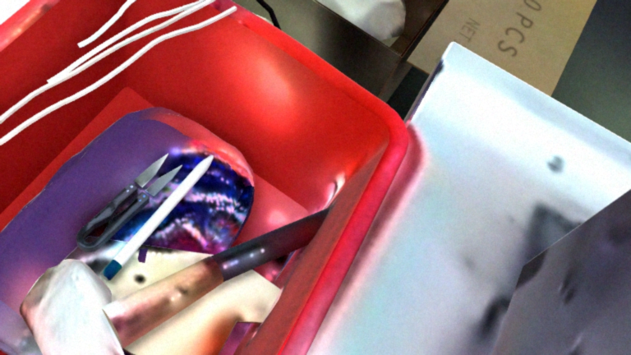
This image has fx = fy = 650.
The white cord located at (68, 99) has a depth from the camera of 480 millimetres.
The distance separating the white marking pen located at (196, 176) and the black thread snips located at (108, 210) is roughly 77 millimetres.
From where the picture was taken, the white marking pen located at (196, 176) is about 549 millimetres away.
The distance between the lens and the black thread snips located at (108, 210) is 513 millimetres.
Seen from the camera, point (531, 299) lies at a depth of 408 millimetres.
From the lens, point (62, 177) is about 532 millimetres away.
